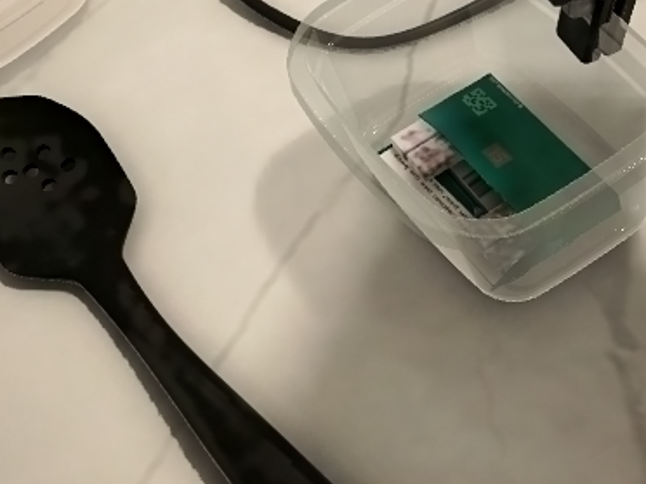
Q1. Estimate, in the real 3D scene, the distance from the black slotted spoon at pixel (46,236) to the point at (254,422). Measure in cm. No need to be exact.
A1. ~15 cm

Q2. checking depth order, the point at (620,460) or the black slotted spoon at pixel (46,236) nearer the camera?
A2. Should be the point at (620,460).

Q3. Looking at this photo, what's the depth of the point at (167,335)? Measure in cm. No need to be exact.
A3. Around 49 cm.

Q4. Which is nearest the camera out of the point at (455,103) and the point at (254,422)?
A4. Going with the point at (254,422).

